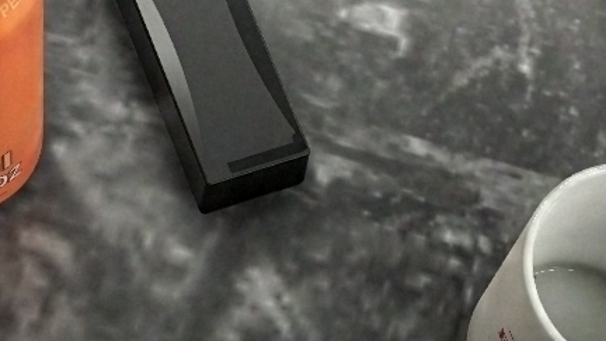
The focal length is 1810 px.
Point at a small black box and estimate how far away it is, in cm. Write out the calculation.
Location: (195, 63)
Opposite edges: (147, 77), (260, 33)
Size in the image = sqrt((260 - 147)**2 + (77 - 33)**2) = 121 px
Real size ~ 4.9 cm
Distance = focal length * real size / size in the image = 1810 * 4.9 / 121 = 73.3 cm
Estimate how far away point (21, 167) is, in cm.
67.6
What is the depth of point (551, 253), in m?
0.693
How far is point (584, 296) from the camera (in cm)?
70.2
